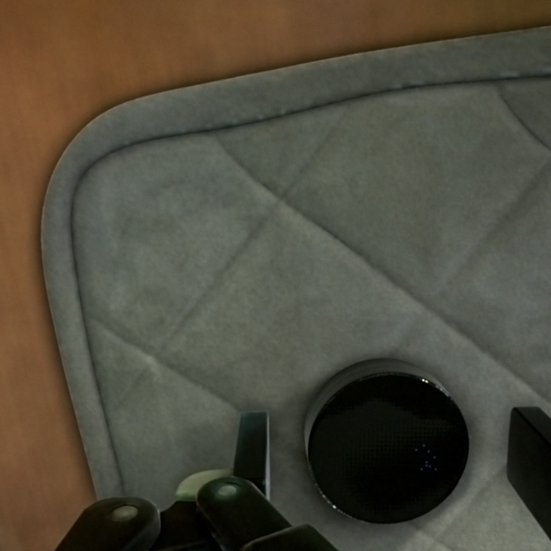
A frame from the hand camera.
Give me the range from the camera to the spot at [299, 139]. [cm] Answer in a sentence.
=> The camera is 16.1 cm from the spot at [299, 139].
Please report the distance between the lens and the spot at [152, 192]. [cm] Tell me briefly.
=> Looks like 16.3 cm.
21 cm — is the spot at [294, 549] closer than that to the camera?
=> Yes
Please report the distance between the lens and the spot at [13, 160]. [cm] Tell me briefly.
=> Estimated at 16.9 cm.
